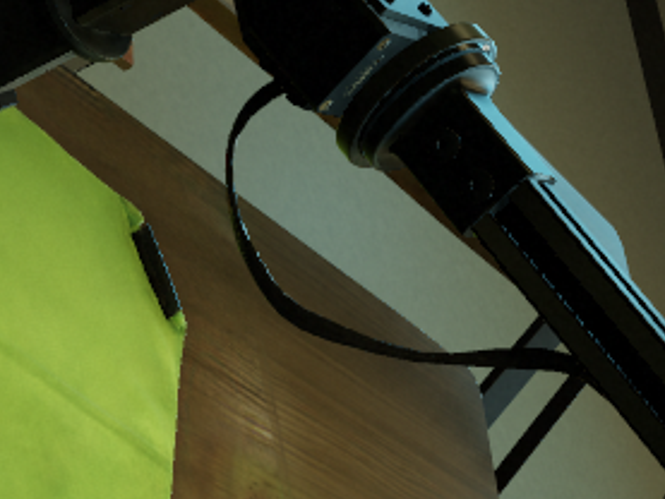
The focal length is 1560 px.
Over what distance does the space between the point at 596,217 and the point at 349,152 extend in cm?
72.8

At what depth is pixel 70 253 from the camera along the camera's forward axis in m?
0.769

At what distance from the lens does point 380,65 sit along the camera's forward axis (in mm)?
405

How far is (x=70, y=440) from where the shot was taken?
2.338ft

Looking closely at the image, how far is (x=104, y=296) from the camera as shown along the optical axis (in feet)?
2.560

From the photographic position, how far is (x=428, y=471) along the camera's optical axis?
1.035m

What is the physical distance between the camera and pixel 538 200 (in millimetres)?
400

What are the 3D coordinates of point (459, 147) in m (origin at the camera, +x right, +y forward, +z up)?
(0.032, 0.407, 0.026)

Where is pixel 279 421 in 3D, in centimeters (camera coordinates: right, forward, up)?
(-3.0, 89.1, -9.8)

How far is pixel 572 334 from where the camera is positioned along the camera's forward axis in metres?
0.395

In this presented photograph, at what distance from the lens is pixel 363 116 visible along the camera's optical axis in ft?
1.336

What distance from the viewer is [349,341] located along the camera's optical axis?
41.9cm

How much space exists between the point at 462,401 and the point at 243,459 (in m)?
0.317

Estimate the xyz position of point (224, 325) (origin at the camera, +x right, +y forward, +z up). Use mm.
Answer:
(-61, 877, -43)
